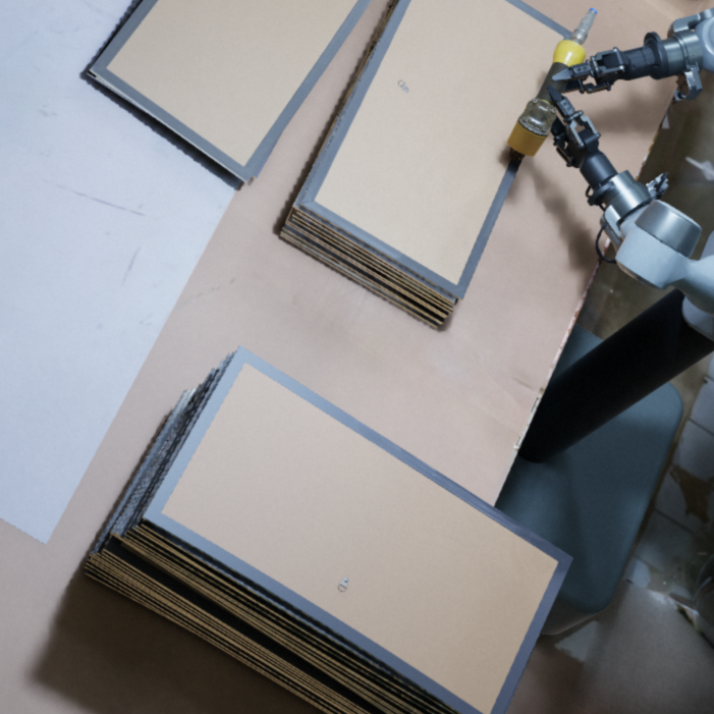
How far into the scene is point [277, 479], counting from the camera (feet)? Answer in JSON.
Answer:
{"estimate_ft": 9.8}
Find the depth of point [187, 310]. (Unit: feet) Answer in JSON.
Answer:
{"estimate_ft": 11.0}
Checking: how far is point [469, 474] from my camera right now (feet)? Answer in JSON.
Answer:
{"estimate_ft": 11.3}
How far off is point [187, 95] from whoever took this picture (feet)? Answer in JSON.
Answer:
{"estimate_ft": 11.3}
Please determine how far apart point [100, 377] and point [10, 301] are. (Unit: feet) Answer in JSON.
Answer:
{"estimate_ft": 0.6}
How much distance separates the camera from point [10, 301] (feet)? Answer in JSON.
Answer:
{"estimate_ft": 10.6}
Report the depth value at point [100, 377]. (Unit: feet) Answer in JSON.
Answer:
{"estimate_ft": 10.7}
